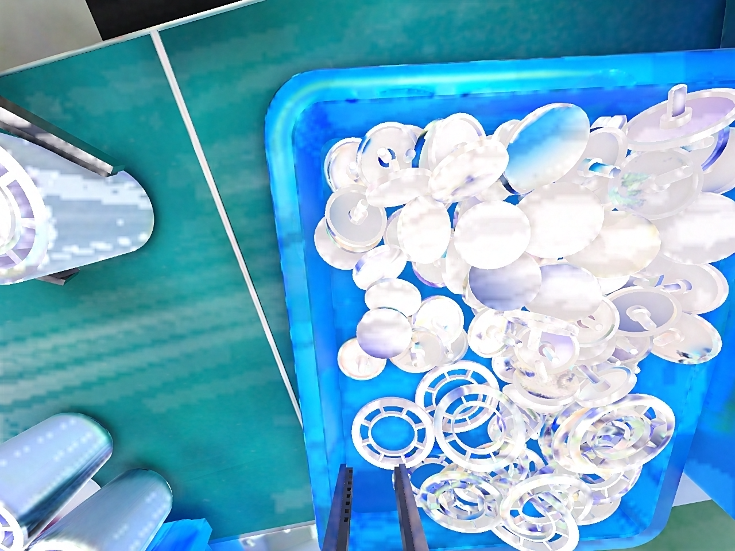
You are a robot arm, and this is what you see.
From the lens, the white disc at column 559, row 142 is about 3.8 inches away.
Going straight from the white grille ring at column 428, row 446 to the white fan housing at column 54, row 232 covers 8.9 inches.
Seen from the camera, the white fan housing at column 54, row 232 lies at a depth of 3.6 inches.
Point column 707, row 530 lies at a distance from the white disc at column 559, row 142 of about 15.5 inches.
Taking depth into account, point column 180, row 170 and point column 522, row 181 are 7.0 inches apart.
